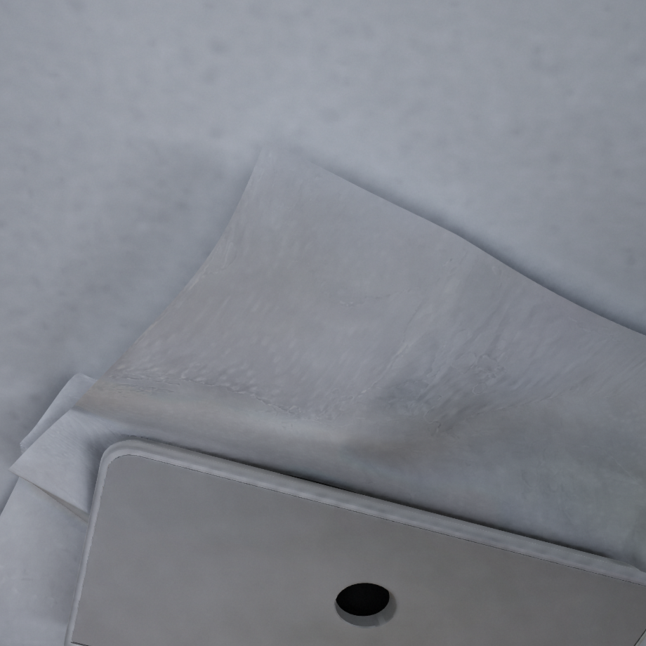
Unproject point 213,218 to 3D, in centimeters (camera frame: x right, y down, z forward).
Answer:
(-3.1, -2.9, 29.7)

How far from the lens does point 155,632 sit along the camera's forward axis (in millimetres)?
344

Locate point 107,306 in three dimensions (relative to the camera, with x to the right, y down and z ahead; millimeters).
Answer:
(-65, -5, 317)

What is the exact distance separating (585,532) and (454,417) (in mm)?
71

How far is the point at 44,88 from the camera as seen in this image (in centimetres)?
27.8

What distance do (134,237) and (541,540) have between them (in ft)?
0.528

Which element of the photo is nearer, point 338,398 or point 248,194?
point 248,194

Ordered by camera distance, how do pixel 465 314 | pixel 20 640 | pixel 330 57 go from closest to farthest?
1. pixel 330 57
2. pixel 465 314
3. pixel 20 640

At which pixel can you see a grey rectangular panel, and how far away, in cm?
(348, 633), 33.8 cm

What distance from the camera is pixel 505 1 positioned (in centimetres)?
25.8

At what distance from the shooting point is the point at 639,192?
28.3cm

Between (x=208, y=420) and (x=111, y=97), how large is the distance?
9.4 centimetres

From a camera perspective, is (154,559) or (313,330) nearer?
(313,330)

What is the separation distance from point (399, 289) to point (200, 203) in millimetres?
62

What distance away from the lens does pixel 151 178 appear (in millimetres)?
291

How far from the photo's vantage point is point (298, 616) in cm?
33.5

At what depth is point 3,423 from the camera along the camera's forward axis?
347mm

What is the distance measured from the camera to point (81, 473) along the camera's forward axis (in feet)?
1.038
